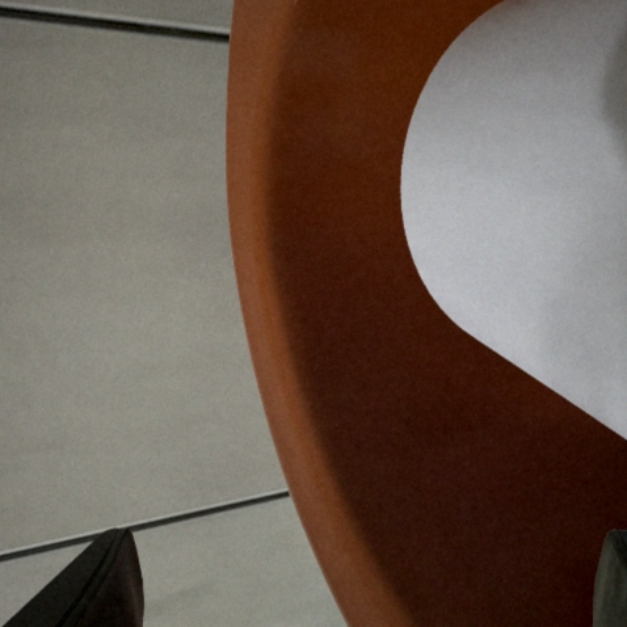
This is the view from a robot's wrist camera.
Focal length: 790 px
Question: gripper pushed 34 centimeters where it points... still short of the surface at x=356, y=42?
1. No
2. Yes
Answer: 1

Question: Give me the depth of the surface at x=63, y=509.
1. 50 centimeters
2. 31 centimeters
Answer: 1

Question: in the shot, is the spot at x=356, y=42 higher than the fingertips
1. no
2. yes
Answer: 2

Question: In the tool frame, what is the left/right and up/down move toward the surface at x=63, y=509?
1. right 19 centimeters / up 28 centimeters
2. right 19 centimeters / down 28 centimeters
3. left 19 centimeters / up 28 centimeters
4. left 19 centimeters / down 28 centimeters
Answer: 4

